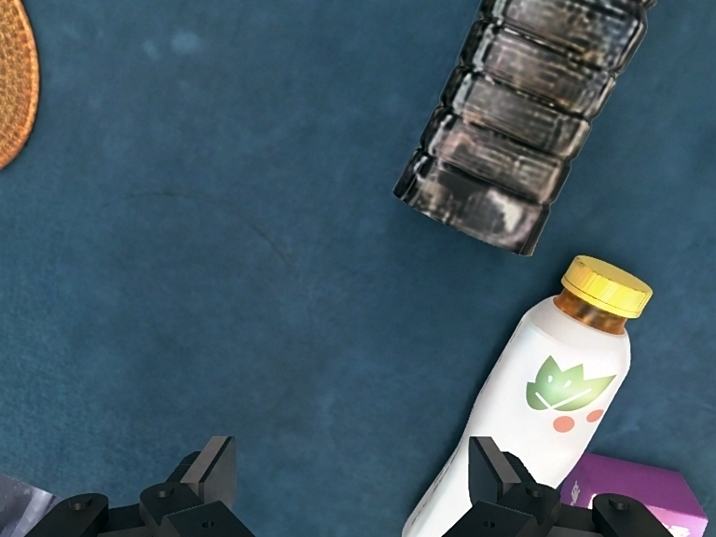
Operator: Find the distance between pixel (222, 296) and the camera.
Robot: roughly 34.8 centimetres
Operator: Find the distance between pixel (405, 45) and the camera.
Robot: roughly 28.8 centimetres
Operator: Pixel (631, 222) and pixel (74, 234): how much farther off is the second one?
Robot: roughly 4.9 centimetres
